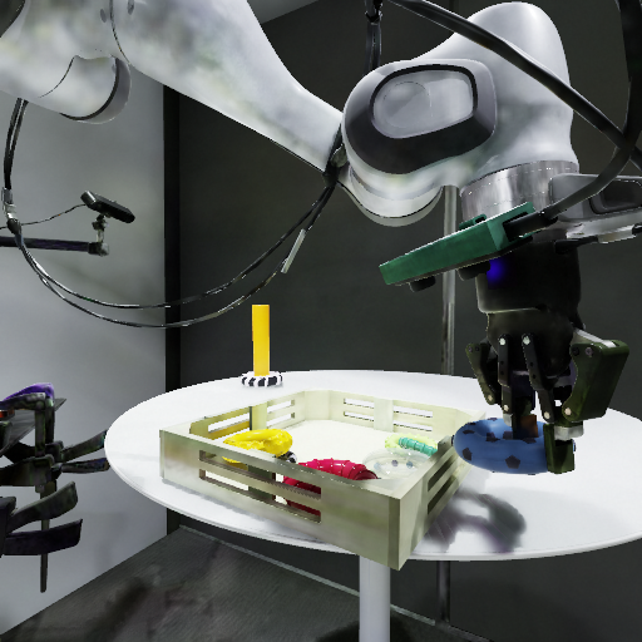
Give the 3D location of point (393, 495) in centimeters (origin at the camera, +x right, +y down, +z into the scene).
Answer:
(5.2, 12.6, 29.0)

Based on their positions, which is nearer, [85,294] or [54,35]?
[54,35]

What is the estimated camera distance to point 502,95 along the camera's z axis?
29.2 cm

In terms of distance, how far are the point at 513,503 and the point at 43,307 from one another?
5.997ft

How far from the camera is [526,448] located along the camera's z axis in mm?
313

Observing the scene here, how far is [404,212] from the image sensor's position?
1.310ft

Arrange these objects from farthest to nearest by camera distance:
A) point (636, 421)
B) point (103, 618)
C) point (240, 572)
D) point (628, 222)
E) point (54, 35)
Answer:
point (240, 572) > point (103, 618) > point (636, 421) > point (54, 35) > point (628, 222)

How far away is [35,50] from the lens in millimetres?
369

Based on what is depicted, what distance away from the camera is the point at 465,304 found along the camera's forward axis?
1521 millimetres

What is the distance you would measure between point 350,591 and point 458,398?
4.494 feet

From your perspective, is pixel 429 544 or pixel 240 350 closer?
pixel 429 544

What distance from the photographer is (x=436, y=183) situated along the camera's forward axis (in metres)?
0.344

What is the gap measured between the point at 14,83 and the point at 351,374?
0.927m

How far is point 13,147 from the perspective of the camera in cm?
54.8

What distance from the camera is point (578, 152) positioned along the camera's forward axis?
4.399ft

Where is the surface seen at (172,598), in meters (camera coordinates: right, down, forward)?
(-0.636, 1.188, 1.719)

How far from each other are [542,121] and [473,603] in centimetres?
178.6
